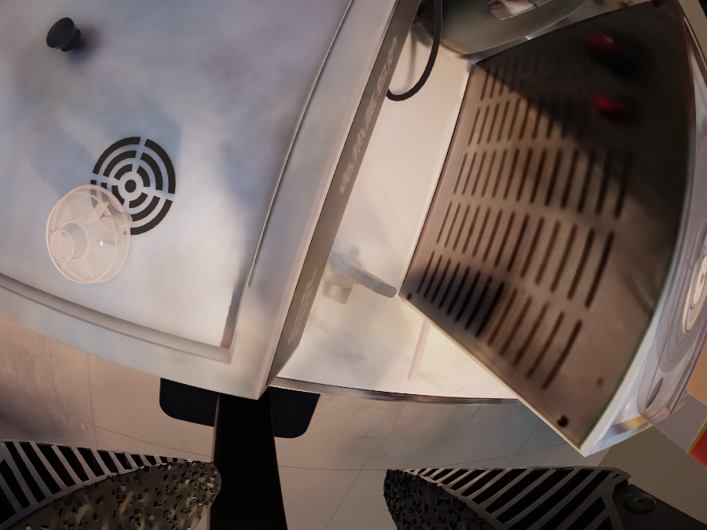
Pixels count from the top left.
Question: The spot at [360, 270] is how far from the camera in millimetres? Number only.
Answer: 300

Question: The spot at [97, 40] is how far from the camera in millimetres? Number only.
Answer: 140

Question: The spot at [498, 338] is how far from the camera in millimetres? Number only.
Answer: 243

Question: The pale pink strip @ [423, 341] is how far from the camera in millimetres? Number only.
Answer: 442

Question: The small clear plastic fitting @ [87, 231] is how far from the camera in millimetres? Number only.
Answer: 158

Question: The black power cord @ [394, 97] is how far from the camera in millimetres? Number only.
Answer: 326

